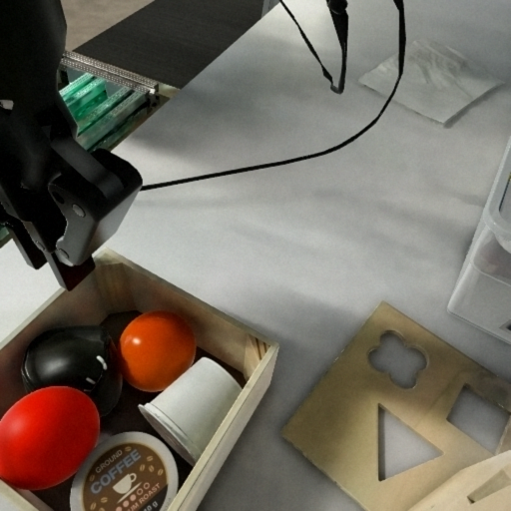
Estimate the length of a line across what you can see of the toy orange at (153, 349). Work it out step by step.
Real size: about 4.9 cm
Opposite edges: (123, 377), (187, 321)
Size in pixels = sqrt((187 - 123)^2 + (377 - 321)^2) = 85 px
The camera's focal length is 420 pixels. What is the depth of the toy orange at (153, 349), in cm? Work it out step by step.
Depth = focal length * real size / size in pixels = 420 * 4.9 / 85 = 24.2 cm
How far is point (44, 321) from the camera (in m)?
0.25
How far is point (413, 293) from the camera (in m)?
0.34
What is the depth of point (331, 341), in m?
0.31
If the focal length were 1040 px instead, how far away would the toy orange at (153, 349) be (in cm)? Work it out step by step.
Depth = focal length * real size / size in pixels = 1040 * 4.9 / 85 = 60.0 cm
